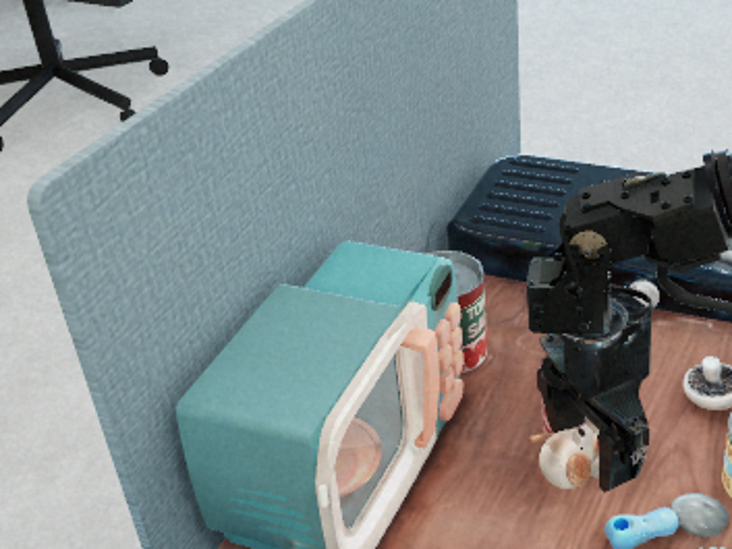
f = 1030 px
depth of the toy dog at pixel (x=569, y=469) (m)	0.623
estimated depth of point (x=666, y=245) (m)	0.507
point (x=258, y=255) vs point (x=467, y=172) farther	point (x=467, y=172)
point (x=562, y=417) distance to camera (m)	0.657
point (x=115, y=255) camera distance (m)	0.591
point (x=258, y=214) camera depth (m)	0.712
